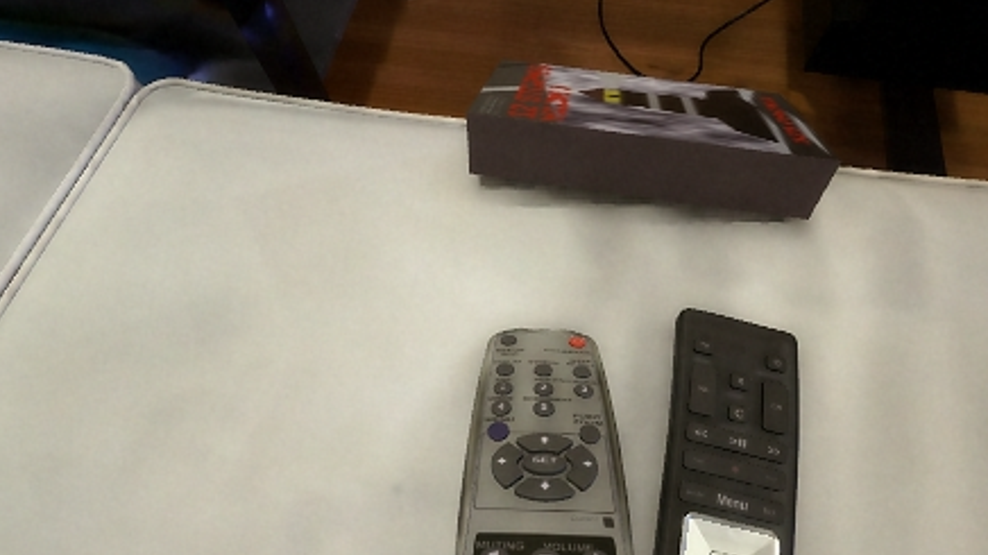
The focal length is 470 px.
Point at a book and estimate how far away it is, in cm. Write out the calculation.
Position in the image: (703, 125)
Opposite edges: (467, 112), (840, 163)
Apparent span = sqrt((840 - 467)^2 + (163 - 112)^2) = 376 px
Actual span: about 17.0 cm
Depth = focal length * actual span / apparent span = 470 * 17.0 / 376 = 21.2 cm
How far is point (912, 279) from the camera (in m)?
0.222
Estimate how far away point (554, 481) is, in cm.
12.7
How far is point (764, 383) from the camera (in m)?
0.174
